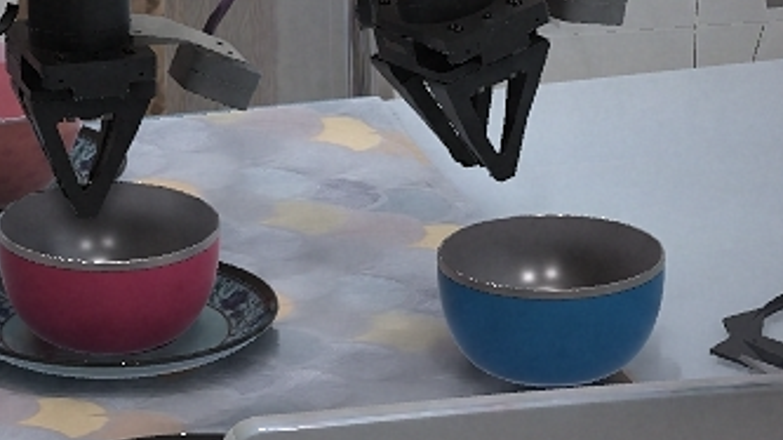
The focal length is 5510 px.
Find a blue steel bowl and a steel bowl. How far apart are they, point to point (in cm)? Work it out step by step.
Blue steel bowl: at (567, 281), depth ≈ 302.0 cm
Steel bowl: at (118, 267), depth ≈ 295.3 cm
Difference across the image ≈ 24.6 cm
Depth difference = 302.0 - 295.3 = 6.7 cm
Total distance = sqrt(difference across the image^2 + depth difference^2) = sqrt(24.6^2 + 6.7^2) = 25.5 cm
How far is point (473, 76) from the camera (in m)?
2.939
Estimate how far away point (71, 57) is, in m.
3.002
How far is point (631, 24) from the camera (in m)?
3.585
